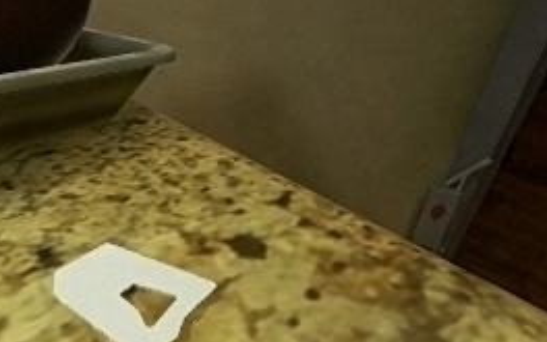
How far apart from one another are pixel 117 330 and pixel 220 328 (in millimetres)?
22

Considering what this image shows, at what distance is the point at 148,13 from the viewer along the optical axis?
0.467 m

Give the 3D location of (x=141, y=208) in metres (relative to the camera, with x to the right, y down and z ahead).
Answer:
(-0.042, 0.012, 0.117)

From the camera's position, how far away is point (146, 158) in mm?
147

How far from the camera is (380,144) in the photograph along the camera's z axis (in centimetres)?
102.7

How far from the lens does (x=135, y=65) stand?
157 mm

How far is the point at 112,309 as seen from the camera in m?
0.077

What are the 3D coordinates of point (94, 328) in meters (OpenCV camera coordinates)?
(-0.038, 0.033, 0.074)

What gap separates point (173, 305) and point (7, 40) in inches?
4.60

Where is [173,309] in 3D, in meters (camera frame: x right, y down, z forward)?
(-0.023, 0.030, 0.080)

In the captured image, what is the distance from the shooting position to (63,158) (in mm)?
140

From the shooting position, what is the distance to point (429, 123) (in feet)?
3.880

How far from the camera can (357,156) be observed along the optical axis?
97.1cm

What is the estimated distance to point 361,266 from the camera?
4.19 inches
